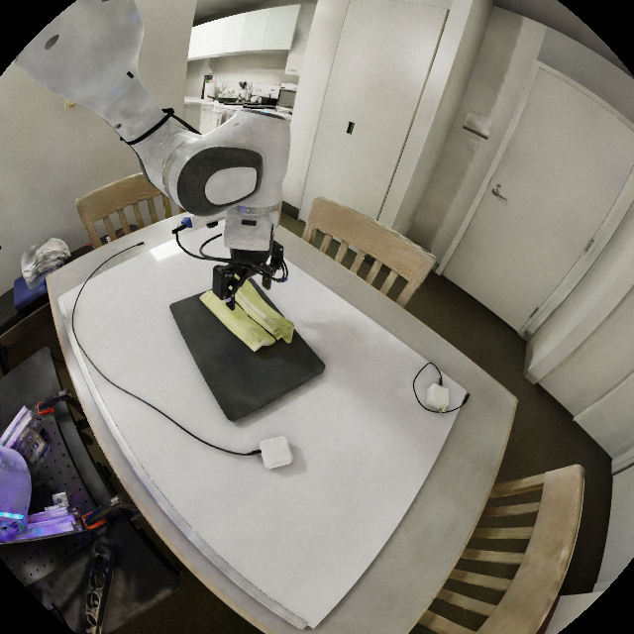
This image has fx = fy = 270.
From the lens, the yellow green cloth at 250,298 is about 55.4 centimetres away.
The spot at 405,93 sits 129.4 centimetres from the camera.
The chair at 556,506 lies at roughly 30.8 centimetres from the camera.
